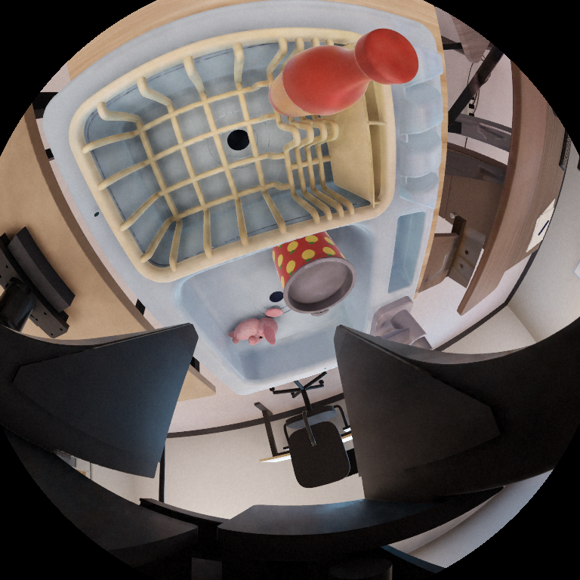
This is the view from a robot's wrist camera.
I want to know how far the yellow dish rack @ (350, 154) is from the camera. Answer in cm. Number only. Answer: 12.6
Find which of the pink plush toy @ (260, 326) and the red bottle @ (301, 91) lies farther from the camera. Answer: pink plush toy
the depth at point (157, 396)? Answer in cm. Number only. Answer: 6.8
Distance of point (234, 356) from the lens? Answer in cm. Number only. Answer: 27.9
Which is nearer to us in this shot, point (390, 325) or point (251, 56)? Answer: point (251, 56)
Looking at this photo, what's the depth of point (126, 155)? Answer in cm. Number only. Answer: 10.8
